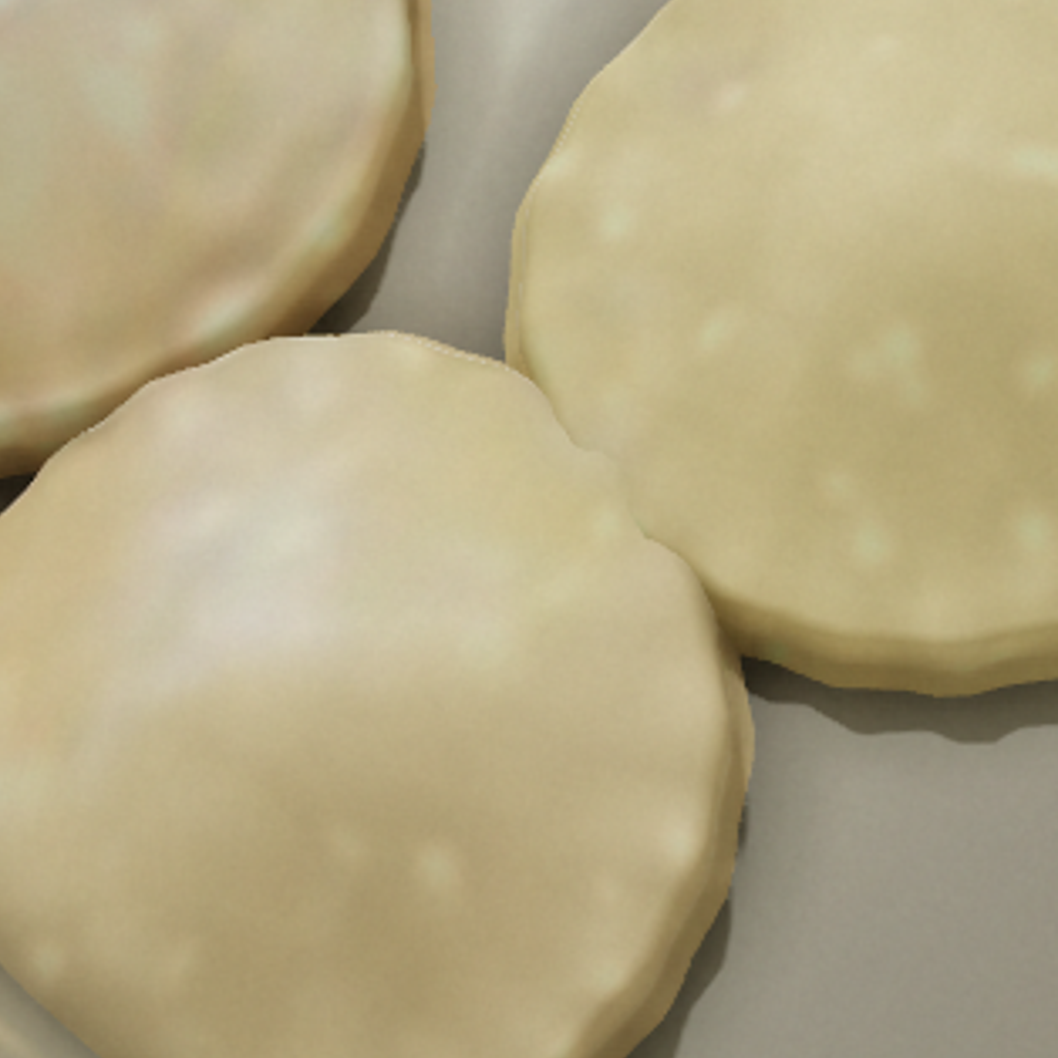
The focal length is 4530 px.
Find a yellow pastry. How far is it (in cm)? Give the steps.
Pixel: (382, 894)
Endpoints: (50, 458), (636, 1044)
Size in the image = √((636 − 50)² + (1044 − 458)²) = 829 px
Actual size ≈ 5.0 cm
Depth = focal length × actual size / size in the image = 4530 × 5.0 / 829 = 27.3 cm
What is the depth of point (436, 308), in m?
0.28
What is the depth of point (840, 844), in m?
0.26
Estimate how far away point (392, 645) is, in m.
0.26
